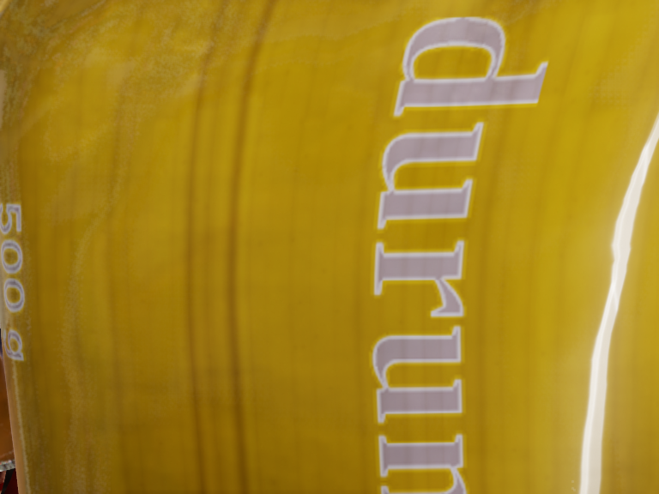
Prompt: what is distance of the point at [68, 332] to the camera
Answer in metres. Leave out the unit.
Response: 0.058

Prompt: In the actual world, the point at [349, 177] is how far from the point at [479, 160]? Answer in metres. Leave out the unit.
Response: 0.010

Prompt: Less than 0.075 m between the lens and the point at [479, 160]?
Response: yes

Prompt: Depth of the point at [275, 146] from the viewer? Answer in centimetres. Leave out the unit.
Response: 5.4

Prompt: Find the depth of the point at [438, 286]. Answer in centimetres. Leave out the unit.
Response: 5.5

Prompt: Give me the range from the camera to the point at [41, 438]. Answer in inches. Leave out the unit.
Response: 2.4

